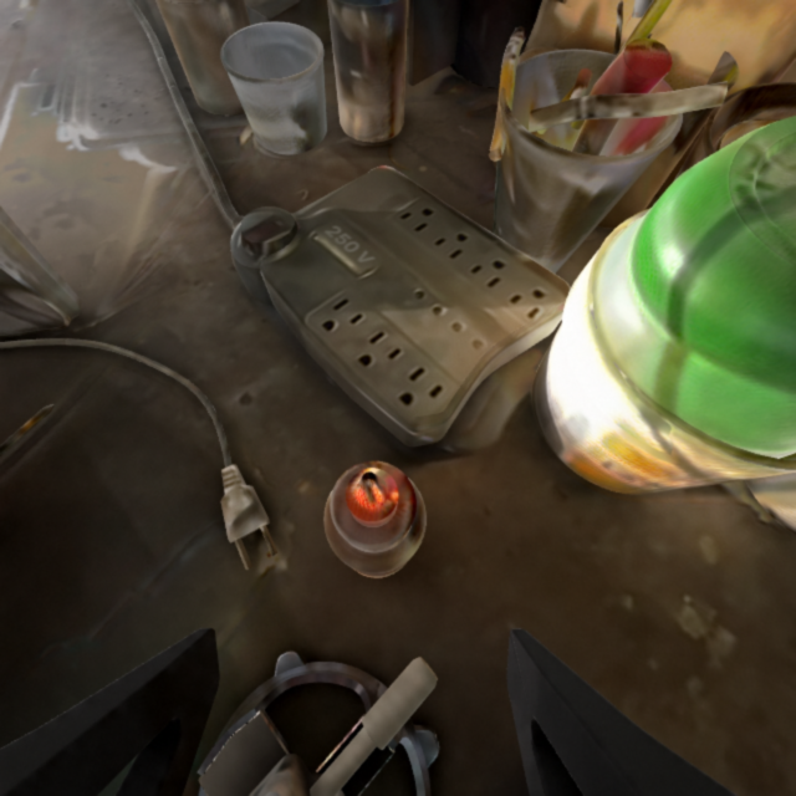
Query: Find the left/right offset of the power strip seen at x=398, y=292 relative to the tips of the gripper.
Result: Right 0.008 m.
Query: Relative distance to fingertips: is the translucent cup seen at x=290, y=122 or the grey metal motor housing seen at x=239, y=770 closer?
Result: The grey metal motor housing.
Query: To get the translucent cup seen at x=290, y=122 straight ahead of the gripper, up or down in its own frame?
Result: Up.
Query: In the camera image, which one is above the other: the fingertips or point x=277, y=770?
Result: The fingertips.
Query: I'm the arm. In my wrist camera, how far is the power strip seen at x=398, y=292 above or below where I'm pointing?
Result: Up 0.084 m.
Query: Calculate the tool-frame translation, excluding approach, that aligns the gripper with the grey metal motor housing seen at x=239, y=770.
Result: Left 0.046 m / down 0.078 m.
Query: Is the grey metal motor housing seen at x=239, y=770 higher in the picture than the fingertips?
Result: No.
